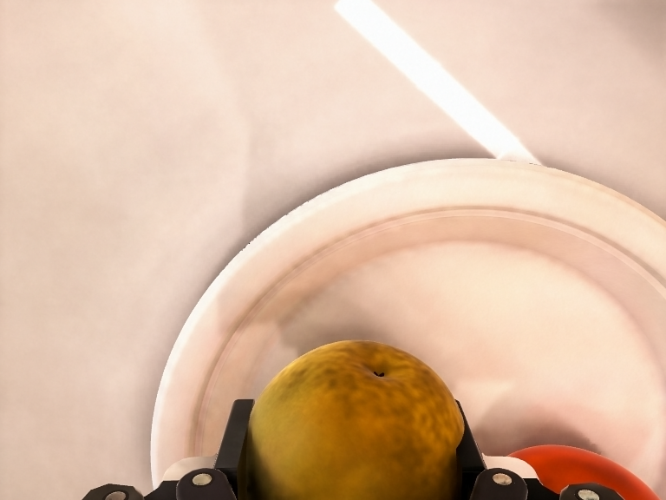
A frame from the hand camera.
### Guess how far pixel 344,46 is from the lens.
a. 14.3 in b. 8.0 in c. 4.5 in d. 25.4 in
b. 8.0 in

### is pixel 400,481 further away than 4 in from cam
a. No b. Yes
b. Yes

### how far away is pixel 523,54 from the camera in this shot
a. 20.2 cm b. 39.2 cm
a. 20.2 cm

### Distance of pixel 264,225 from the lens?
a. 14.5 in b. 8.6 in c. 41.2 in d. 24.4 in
b. 8.6 in

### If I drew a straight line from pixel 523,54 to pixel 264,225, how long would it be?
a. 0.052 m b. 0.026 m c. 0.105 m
c. 0.105 m

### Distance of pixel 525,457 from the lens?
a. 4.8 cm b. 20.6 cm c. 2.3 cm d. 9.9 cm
b. 20.6 cm

